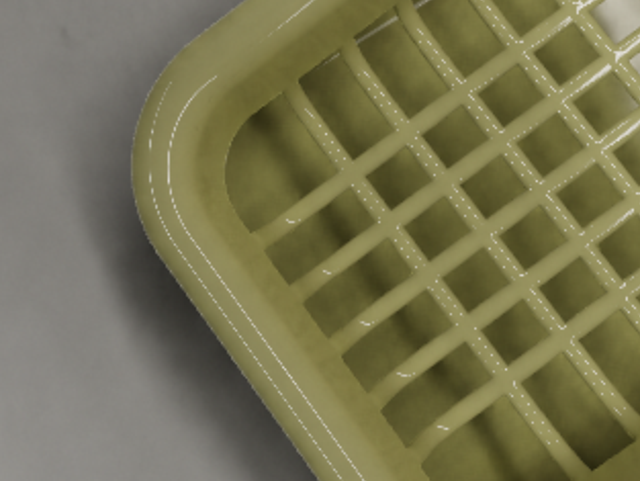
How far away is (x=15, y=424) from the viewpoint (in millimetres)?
158

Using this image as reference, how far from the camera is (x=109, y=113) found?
0.524 ft

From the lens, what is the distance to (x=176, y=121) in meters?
0.13

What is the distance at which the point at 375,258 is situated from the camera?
0.516 feet

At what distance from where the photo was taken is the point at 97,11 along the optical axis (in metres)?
0.16

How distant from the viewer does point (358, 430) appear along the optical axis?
0.417 feet
